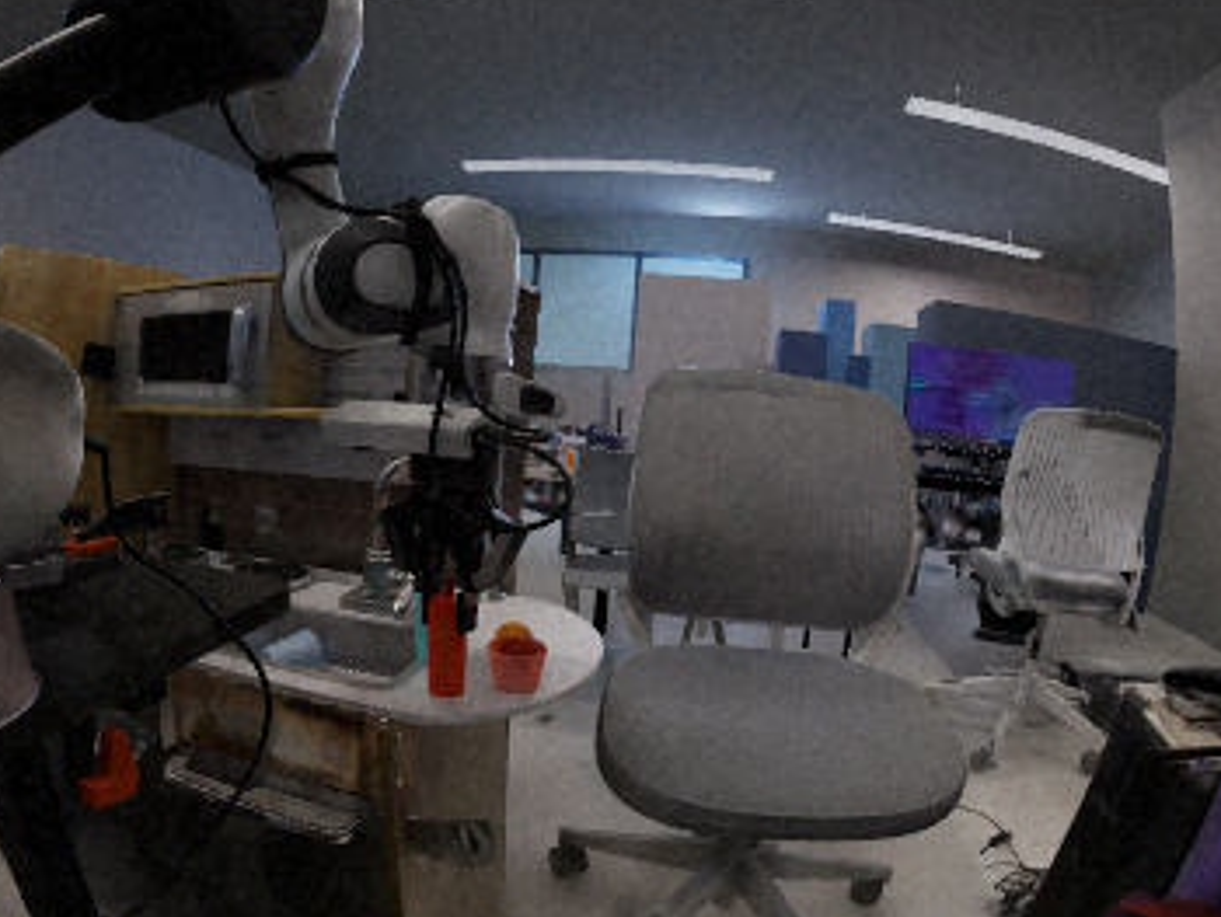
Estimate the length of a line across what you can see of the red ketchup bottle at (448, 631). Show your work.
Actual size ~ 10.2 cm
Edge pixels: (448, 578), (448, 696)
Apparent size = 696 - 578 = 118 px
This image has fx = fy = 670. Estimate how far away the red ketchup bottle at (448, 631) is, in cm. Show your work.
Depth = focal length * actual size / apparent size = 670 * 10.2 / 118 = 57.9 cm
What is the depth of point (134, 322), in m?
0.794
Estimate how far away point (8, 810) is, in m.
0.380
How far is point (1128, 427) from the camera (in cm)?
128.8
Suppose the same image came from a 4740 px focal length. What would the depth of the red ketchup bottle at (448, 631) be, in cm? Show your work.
Depth = focal length * actual size / apparent size = 4740 * 10.2 / 118 = 409.7 cm
